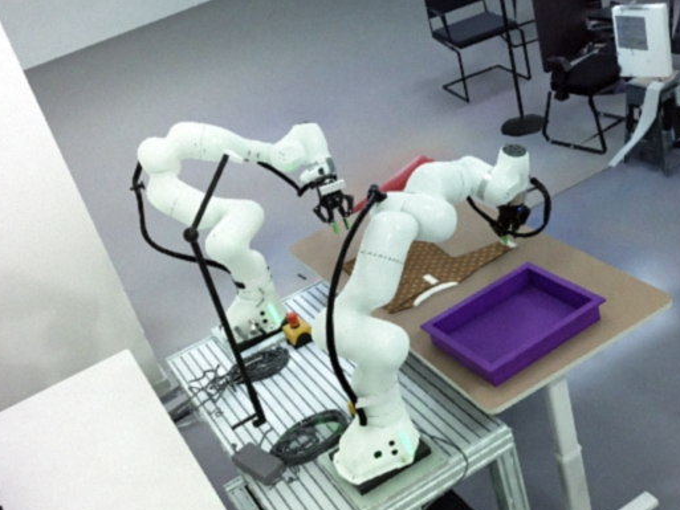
The distance from the camera to the tub near [499, 335] comes out to 2.29 meters.
The distance from the camera to the emergency stop button near [302, 330] comes out to 2.73 meters.
The distance from the camera to the spot at [362, 360] comes out to 1.99 meters.
The distance from the camera to the spot at [589, 338] comes out to 2.19 meters.
